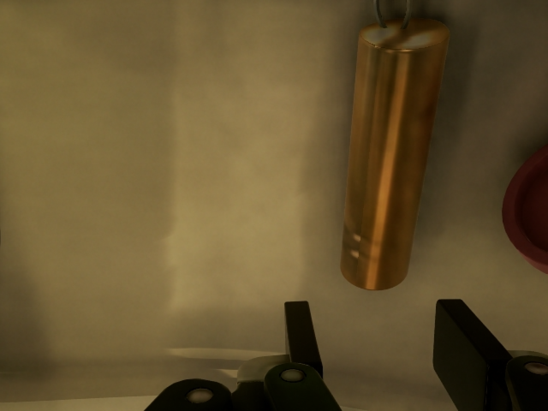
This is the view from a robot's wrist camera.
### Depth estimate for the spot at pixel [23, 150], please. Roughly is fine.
about 19cm

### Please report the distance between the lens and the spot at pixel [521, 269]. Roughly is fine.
about 22cm

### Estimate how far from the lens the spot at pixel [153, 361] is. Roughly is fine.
about 26cm

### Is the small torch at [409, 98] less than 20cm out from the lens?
yes

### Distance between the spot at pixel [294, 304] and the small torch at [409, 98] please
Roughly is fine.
about 6cm

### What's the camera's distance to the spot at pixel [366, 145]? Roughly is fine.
about 17cm

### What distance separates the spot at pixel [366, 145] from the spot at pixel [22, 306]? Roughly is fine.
about 16cm

